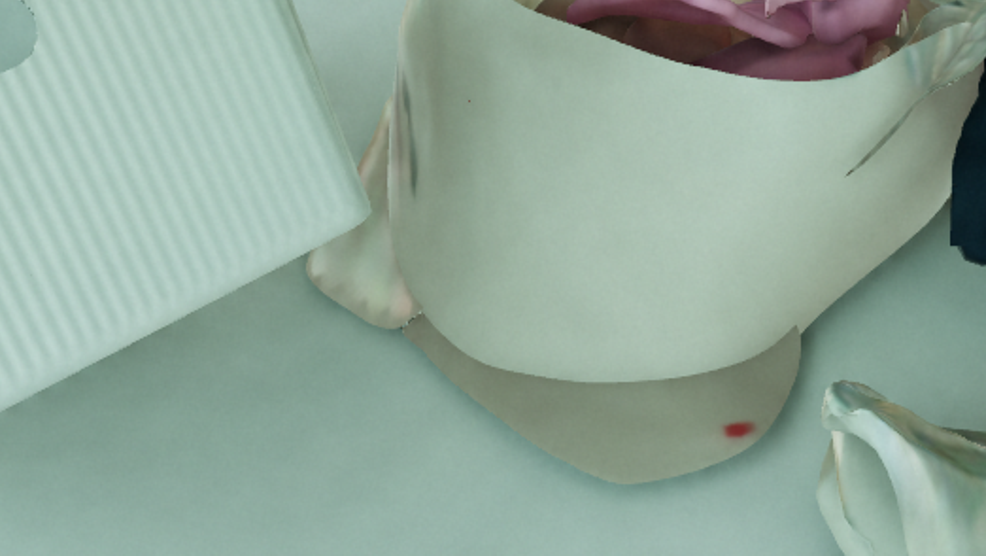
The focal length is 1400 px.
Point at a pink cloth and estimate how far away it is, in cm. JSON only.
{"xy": [801, 23], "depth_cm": 73.8}
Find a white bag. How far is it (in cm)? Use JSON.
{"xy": [633, 286], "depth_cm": 64.2}
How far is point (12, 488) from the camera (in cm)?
67.1
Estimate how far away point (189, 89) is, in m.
0.47
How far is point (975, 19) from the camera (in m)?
0.69
